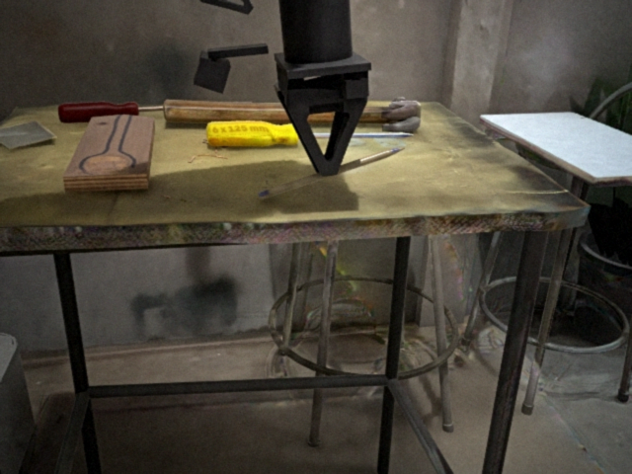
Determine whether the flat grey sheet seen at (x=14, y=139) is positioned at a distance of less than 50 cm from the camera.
No
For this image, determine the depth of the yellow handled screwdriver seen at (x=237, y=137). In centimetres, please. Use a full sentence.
The distance from the camera to the yellow handled screwdriver seen at (x=237, y=137) comes out to 68.5 cm.
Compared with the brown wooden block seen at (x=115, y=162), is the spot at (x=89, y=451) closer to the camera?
No
